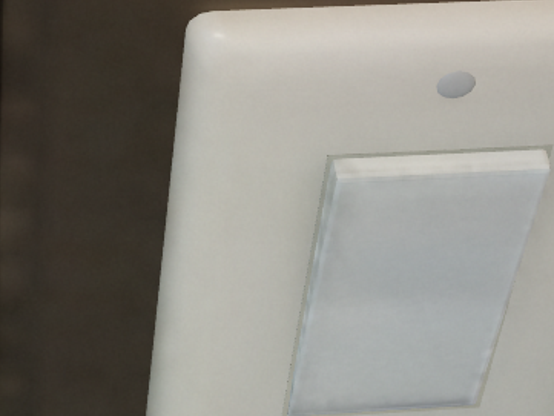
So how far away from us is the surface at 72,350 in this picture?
40.0 cm
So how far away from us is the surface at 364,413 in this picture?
41.5 cm
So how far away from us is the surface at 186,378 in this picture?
40.1 cm
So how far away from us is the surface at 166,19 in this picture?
34.3 cm
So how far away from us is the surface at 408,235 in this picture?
37.4 cm
